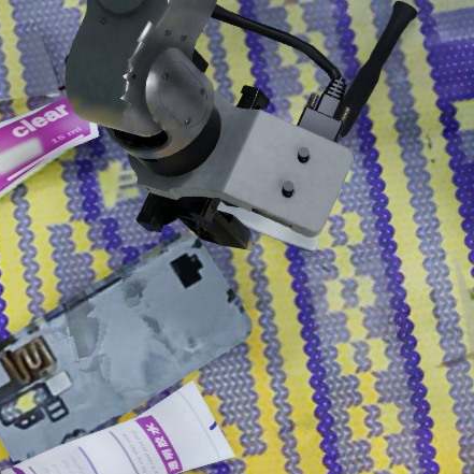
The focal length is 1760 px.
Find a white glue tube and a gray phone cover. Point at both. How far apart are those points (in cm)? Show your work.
White glue tube: at (129, 467), depth ≈ 100.2 cm
Gray phone cover: at (84, 355), depth ≈ 103.5 cm
Difference across the image ≈ 6.7 cm
Depth difference = 103.5 - 100.2 = 3.3 cm
Total distance = sqrt(difference across the image^2 + depth difference^2) = sqrt(6.7^2 + 3.3^2) = 7.5 cm
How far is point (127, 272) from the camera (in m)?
1.045
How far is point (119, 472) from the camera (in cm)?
100.2
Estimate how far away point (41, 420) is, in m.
1.027
